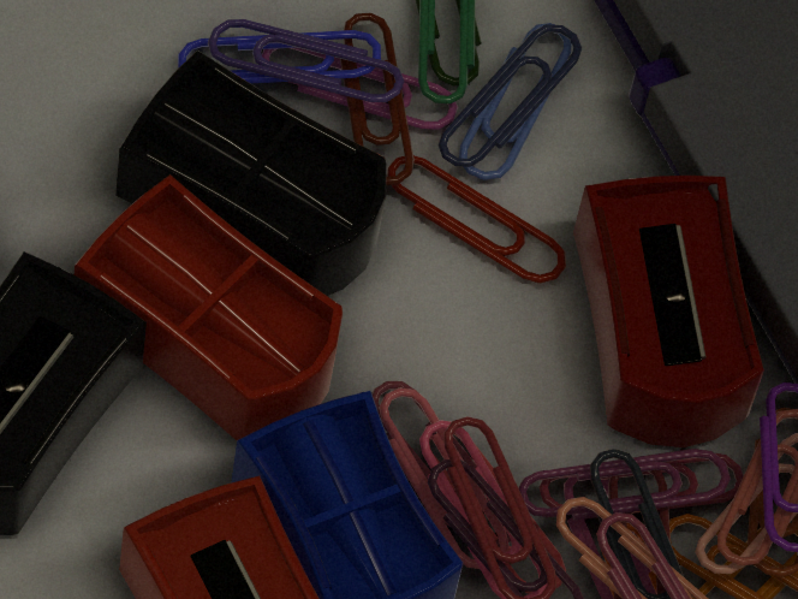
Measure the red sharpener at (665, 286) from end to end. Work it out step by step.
Physical span ≈ 3.8 cm
Edge pixels: (646, 177), (694, 444)
Span in pixels = √((694 - 646)² + (444 - 177)²) = 271 px
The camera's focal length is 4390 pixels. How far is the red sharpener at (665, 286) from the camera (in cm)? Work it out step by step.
Distance from the camera = focal length · physical span / span in pixels = 4390 · 3.8 / 271 = 61.6 cm
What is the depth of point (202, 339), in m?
0.600
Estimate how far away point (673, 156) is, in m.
0.622
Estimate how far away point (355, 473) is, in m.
0.589
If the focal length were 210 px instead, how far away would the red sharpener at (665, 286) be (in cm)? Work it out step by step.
Distance from the camera = focal length · physical span / span in pixels = 210 · 3.8 / 271 = 2.9 cm
